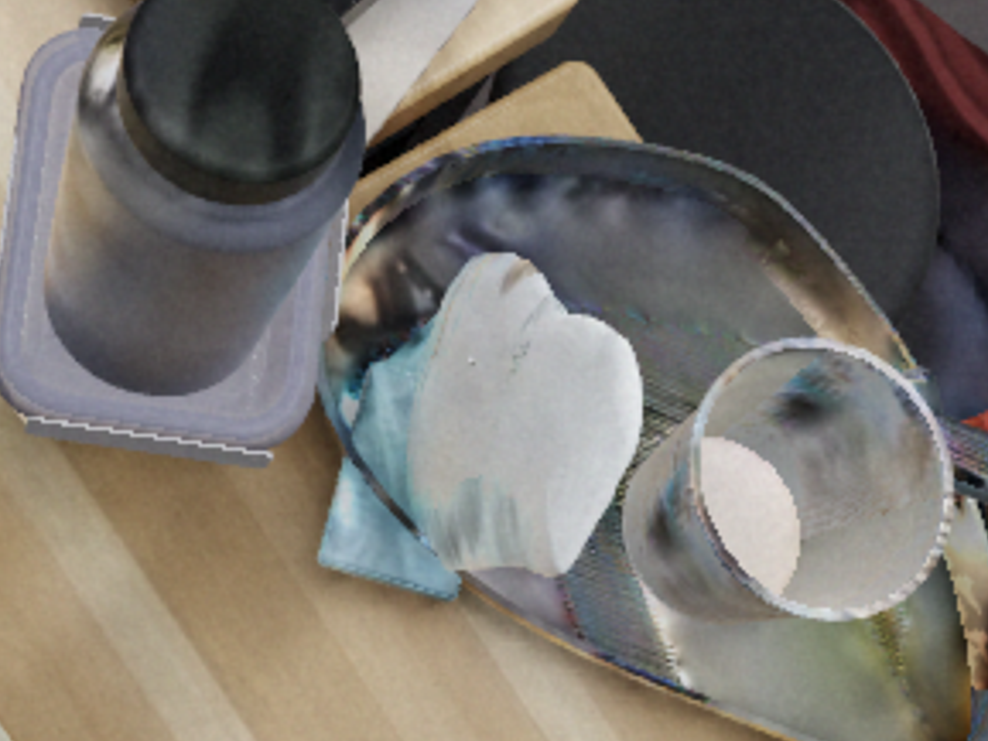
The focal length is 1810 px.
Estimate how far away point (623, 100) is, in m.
1.054
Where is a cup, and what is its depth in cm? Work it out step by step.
Position in the image: (825, 462)
Opposite edges: (632, 481), (952, 481)
Apparent span = 952 - 632 = 320 px
Physical span: about 13.2 cm
Depth = focal length * physical span / apparent span = 1810 * 13.2 / 320 = 74.7 cm
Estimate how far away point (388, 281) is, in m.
0.790
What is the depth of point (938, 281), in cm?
116.3
